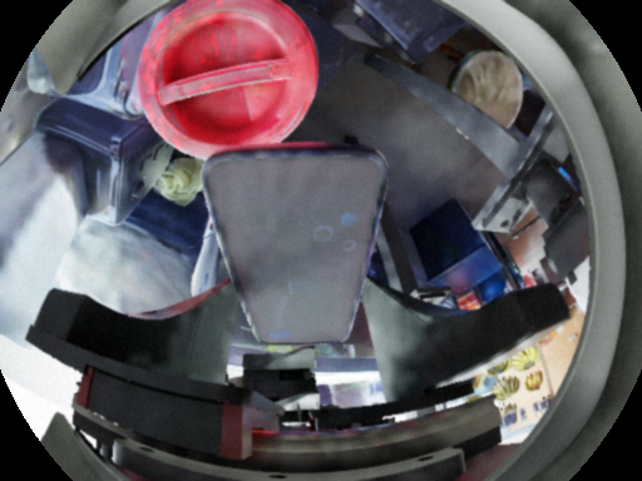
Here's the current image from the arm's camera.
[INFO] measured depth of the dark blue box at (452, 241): 53 inches
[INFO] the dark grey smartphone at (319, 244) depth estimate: 5 inches
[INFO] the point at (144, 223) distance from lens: 18 inches
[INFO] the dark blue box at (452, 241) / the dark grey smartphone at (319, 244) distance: 58 inches
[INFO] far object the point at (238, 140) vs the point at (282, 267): the point at (238, 140)
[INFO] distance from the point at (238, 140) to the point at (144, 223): 17 inches
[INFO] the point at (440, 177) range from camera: 52 inches
